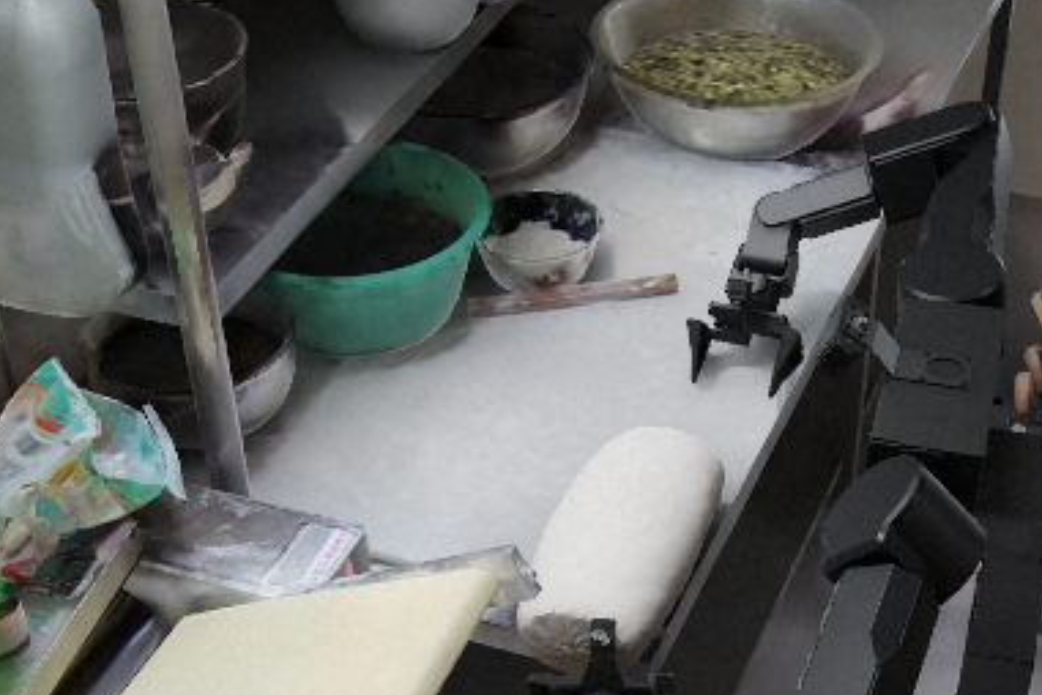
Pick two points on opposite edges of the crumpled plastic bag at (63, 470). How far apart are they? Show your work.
Real span ~ 16.0 cm
Endpoints: (34, 372), (80, 527)
Span in pixels = sqrt((80 - 34)**2 + (527 - 372)**2) = 162 px
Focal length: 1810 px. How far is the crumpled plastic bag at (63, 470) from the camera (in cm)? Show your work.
Depth = focal length * real span / span in pixels = 1810 * 16.0 / 162 = 178.8 cm
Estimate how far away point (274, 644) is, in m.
1.762
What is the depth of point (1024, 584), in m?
1.914
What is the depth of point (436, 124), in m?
2.608
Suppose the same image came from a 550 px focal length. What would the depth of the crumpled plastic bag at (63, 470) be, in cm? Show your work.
Depth = focal length * real span / span in pixels = 550 * 16.0 / 162 = 54.3 cm
